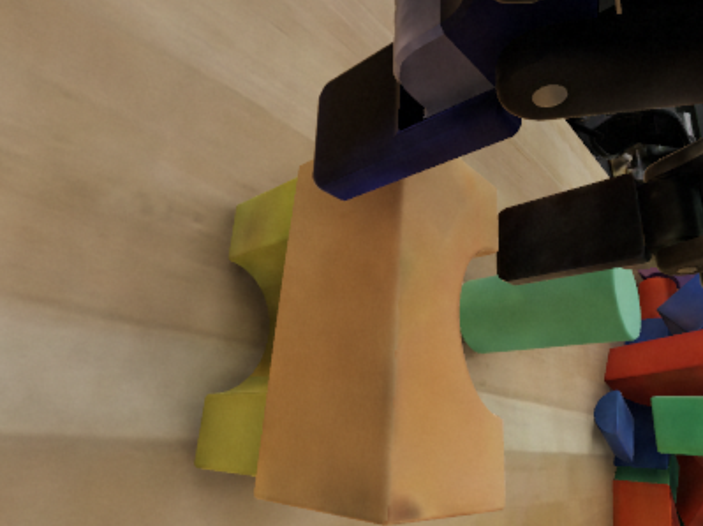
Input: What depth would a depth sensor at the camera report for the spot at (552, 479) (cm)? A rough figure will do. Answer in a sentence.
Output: The z-distance from the camera to the spot at (552, 479) is 26cm.
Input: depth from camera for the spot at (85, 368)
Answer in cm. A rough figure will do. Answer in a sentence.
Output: The range from the camera to the spot at (85, 368) is 12cm.
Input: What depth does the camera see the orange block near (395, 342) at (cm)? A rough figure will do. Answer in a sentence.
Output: The orange block near (395, 342) sits 8cm from the camera.
